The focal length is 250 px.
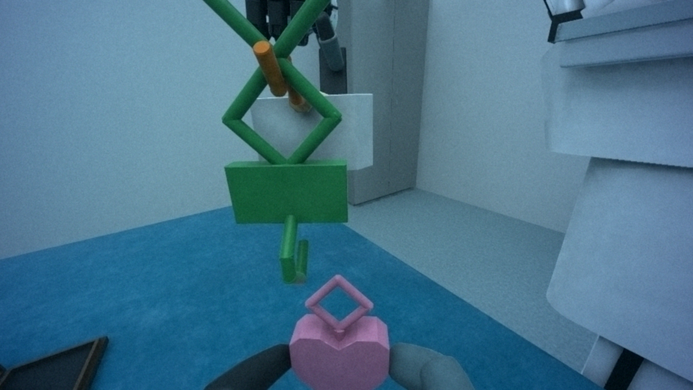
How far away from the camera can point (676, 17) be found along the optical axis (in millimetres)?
140

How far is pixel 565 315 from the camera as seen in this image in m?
0.244

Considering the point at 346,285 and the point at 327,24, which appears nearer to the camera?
the point at 346,285

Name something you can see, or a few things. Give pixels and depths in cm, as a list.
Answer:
- green hanging ornament (313,198): 7.0 cm
- locket (359,367): 10.9 cm

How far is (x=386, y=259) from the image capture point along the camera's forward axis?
416 millimetres

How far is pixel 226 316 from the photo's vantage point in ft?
1.025

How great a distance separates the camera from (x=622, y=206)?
195 millimetres

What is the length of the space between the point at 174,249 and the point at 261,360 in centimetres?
46.6

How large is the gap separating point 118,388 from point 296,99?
1.097ft

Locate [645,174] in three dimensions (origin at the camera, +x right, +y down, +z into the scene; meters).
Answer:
(0.222, -0.015, 0.182)

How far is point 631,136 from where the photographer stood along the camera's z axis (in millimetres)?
179

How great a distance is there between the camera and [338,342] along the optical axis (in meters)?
0.110

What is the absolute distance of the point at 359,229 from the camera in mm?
2017

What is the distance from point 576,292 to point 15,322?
2.127 feet

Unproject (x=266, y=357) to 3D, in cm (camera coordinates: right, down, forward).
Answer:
(-3.4, 7.0, 10.5)

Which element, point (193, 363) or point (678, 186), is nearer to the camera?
point (678, 186)

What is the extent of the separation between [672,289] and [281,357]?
0.931 feet

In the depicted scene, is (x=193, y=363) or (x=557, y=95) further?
(x=193, y=363)
